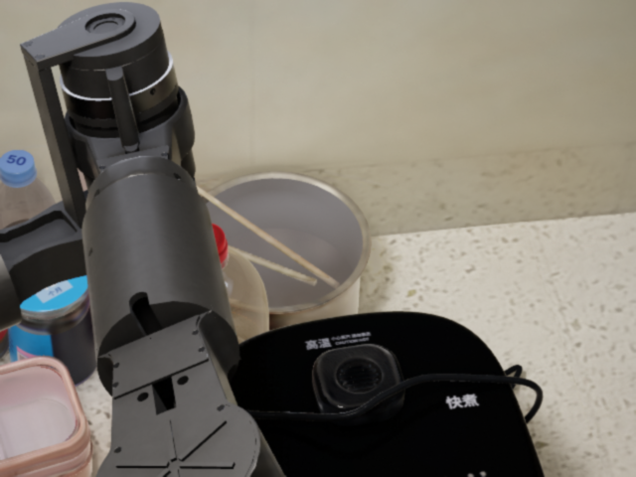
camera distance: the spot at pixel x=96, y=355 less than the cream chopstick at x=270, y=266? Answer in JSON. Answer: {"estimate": true}
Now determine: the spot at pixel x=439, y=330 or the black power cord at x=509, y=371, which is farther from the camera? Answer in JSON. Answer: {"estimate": "black power cord at x=509, y=371"}
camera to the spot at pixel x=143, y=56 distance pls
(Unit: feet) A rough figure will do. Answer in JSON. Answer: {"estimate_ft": 3}
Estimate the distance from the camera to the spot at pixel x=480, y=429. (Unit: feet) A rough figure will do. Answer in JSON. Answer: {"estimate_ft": 4}
